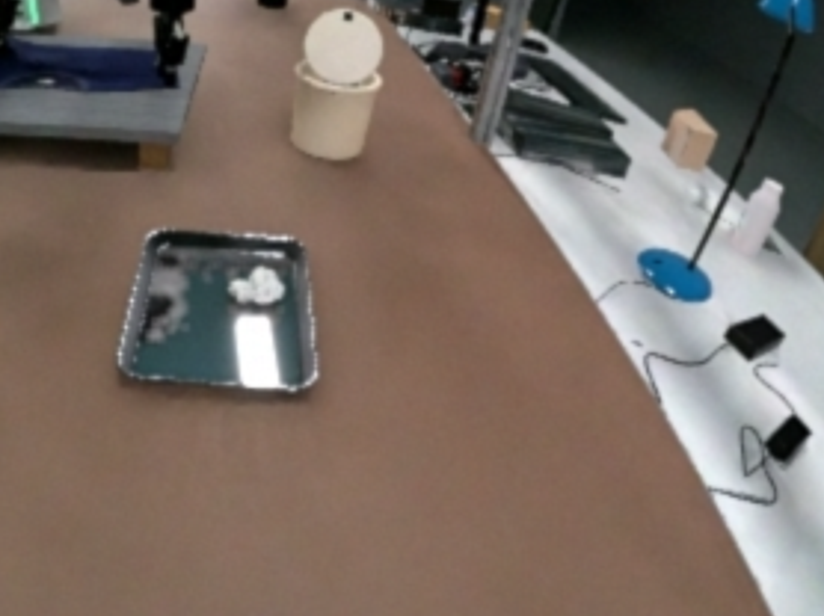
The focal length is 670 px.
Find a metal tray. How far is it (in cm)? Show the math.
Location: (182, 333)
Edge pixels: (130, 303), (314, 318)
Size in pixels = sqrt((314 - 130)^2 + (318 - 303)^2) = 185 px
Physical size: about 20.5 cm
Distance = focal length * physical size / size in pixels = 670 * 20.5 / 185 = 74.2 cm
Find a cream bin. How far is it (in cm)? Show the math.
Location: (327, 131)
Edge pixels: (296, 82), (378, 86)
Size in pixels = sqrt((378 - 296)^2 + (86 - 82)^2) = 82 px
Physical size: about 13.0 cm
Distance = focal length * physical size / size in pixels = 670 * 13.0 / 82 = 106.2 cm
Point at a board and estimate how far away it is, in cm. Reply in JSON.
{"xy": [78, 119], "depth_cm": 92.4}
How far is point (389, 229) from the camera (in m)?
0.94
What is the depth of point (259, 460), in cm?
59.2
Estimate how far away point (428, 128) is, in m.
1.26
